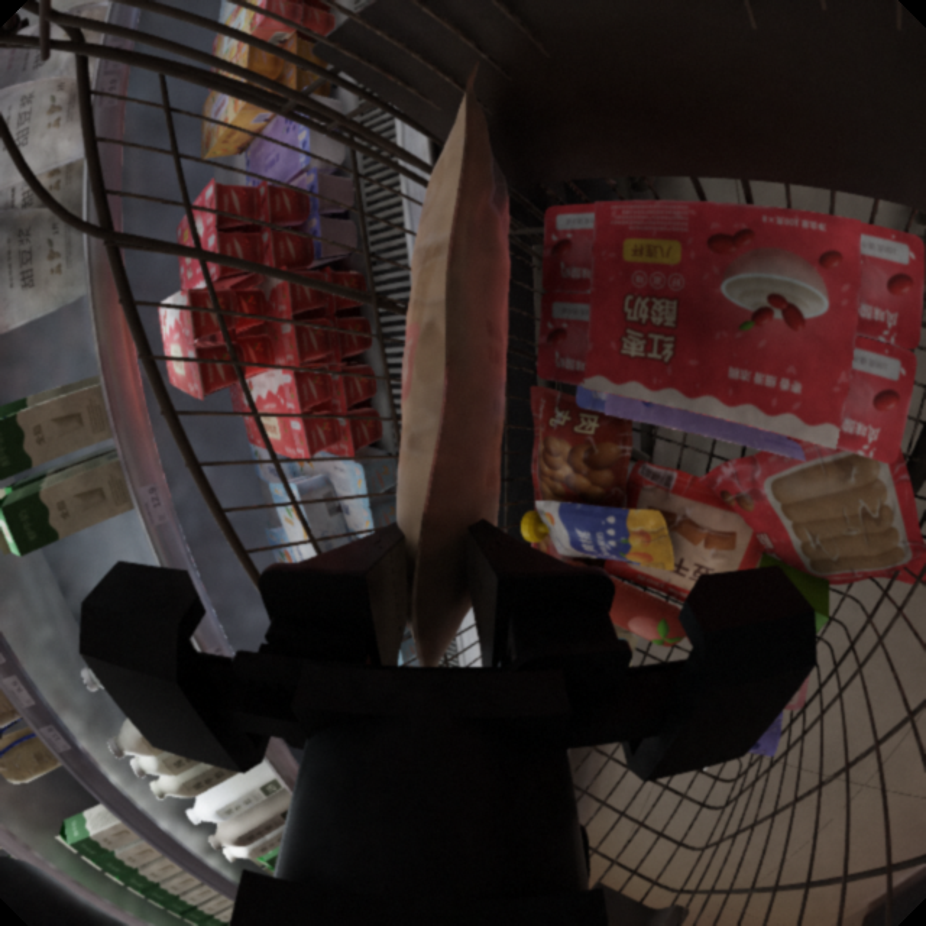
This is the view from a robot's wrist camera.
(1) In image terms, is the shopping cart at pixel (685, 88) left of the end effector? Return a boolean.
Solution: False
(2) how far the drink pouch at pixel (651, 537) from gripper fingers
Solution: Approximately 0.231 metres.
(3) Tell me how much farther the gripper must advance to line up with the shopping cart at pixel (685, 88).
Solution: Approximately 0.014 metres.
